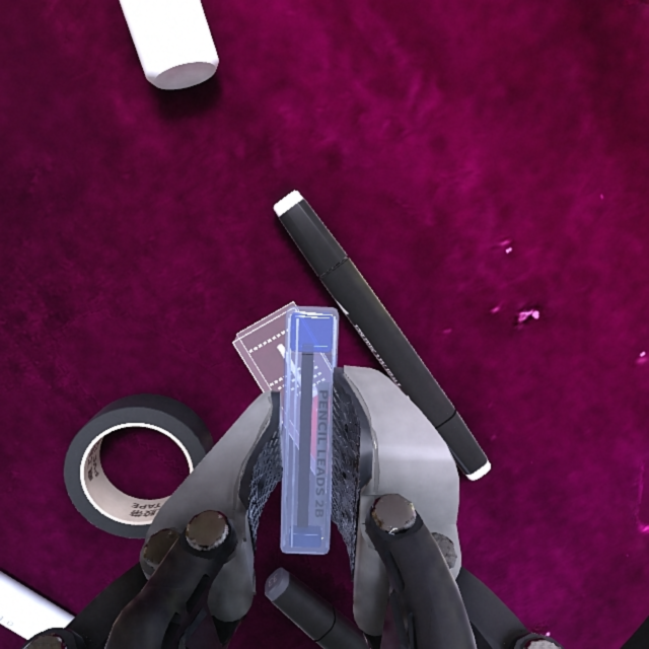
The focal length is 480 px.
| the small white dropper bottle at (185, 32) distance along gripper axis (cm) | 9 |
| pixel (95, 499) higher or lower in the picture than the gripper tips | lower |
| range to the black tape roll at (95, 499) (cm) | 20 |
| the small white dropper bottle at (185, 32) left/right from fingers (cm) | 4 left |
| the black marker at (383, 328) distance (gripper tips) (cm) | 6 |
